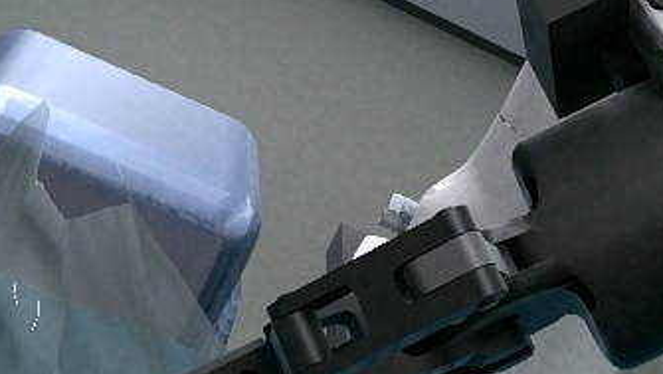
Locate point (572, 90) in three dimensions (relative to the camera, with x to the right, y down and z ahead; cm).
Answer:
(7.8, -3.1, 40.5)

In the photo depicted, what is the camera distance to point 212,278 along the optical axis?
0.793 m

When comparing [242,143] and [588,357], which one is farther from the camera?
[242,143]

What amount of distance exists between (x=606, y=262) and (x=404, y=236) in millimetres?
59

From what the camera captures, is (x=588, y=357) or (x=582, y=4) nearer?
(x=582, y=4)

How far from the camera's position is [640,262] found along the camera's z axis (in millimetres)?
333

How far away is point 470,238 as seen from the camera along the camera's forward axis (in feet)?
1.020

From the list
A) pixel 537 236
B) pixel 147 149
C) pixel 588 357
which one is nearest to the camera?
pixel 537 236

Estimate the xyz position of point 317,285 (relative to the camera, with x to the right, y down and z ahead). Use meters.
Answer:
(-0.003, 0.025, 0.321)

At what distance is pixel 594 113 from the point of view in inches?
14.09

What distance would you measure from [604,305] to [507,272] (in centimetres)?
2.8

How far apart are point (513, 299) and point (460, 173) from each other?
1.274 feet

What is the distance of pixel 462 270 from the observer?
309mm

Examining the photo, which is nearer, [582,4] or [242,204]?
[582,4]

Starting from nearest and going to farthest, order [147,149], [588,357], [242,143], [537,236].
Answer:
[537,236] < [588,357] < [147,149] < [242,143]

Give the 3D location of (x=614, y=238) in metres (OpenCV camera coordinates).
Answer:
(0.076, 0.014, 0.333)

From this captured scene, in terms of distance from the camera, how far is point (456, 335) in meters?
0.346

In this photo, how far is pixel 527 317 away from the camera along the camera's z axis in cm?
36.8

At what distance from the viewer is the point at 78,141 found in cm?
76.8

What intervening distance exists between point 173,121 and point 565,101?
492mm

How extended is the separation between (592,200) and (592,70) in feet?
0.235

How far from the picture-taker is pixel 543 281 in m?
0.335

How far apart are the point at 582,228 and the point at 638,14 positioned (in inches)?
2.65
